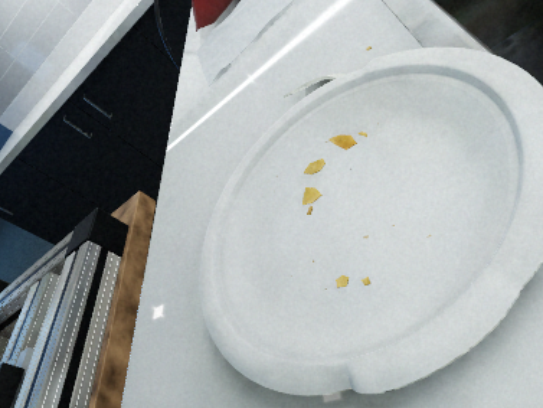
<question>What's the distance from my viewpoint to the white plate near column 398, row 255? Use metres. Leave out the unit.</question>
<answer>0.136</answer>
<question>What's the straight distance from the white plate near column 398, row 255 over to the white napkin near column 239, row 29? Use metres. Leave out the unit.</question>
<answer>0.313</answer>
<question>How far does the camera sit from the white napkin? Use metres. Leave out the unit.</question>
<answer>0.384</answer>
